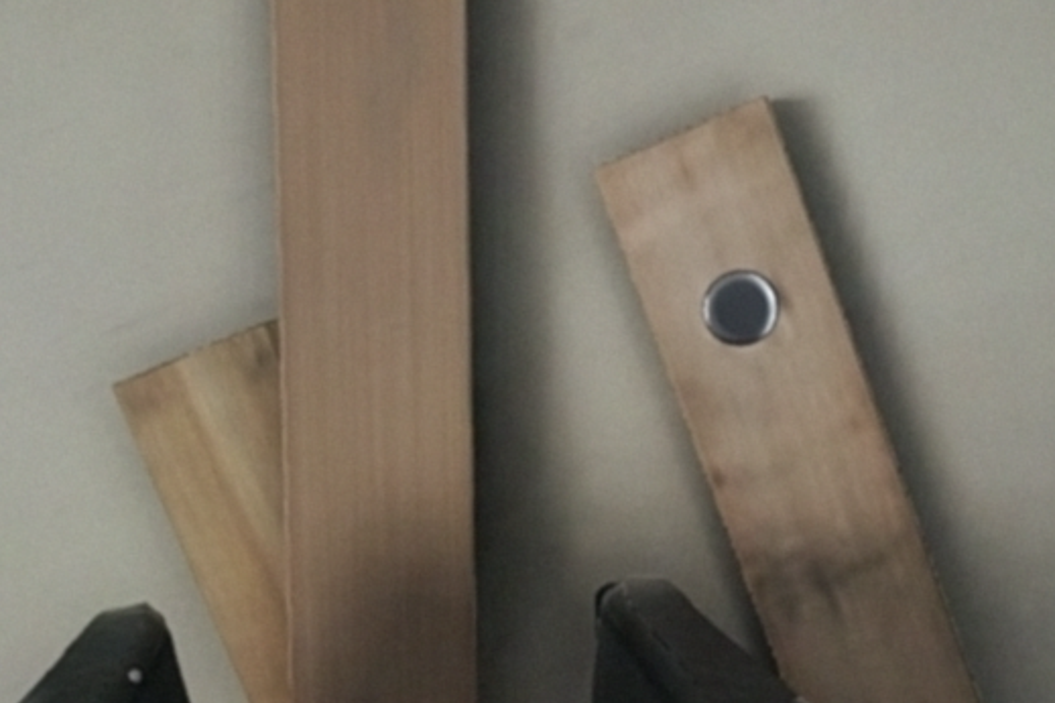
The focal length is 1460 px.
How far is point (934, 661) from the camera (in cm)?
14.1
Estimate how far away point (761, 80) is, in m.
0.140
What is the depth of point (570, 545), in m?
0.151
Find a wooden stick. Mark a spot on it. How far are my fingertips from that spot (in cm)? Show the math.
Where the fingertips would meet: at (394, 679), depth ~ 12.2 cm
Wooden stick: at (379, 659), depth ~ 13.9 cm
Forward = object depth - fingertip depth = 13.9 - 12.2 = 1.7 cm
Right of the fingertips ~ -0.2 cm
Down from the fingertips ~ 0.0 cm
Total distance = sqrt(forward**2 + right**2 + down**2) = sqrt(1.7**2 + (-0.2)**2 + 0.0**2) = 1.7 cm
